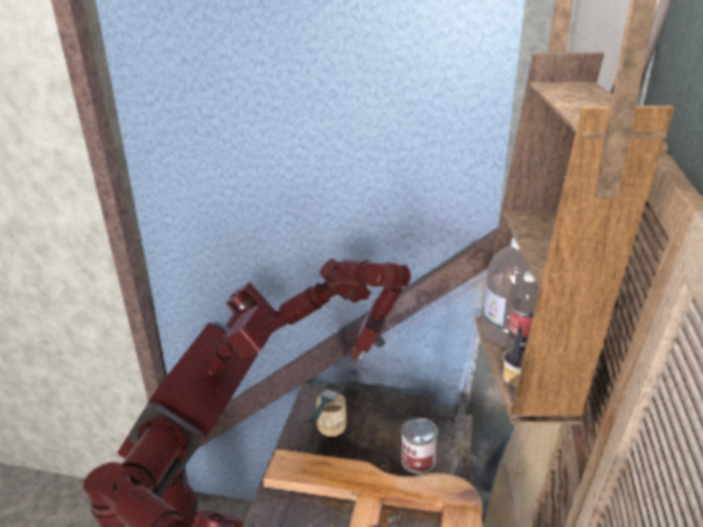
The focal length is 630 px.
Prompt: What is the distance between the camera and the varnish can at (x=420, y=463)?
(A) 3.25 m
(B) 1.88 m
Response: (B) 1.88 m

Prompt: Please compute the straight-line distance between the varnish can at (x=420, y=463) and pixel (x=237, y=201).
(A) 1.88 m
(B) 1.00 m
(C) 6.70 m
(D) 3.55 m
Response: (B) 1.00 m

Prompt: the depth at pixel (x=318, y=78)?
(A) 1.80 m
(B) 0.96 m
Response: (A) 1.80 m

